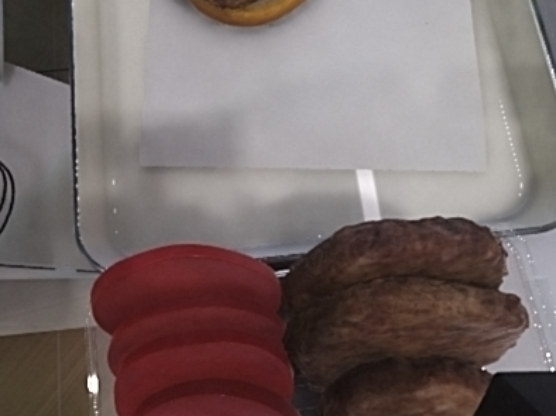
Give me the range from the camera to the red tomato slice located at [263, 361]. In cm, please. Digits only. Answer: 16.8
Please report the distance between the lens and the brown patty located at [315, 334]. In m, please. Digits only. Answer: 0.153
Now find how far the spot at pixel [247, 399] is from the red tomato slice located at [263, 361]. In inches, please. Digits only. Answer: 0.7
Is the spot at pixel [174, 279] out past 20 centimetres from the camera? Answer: No.
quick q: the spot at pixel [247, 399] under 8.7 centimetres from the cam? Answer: No.
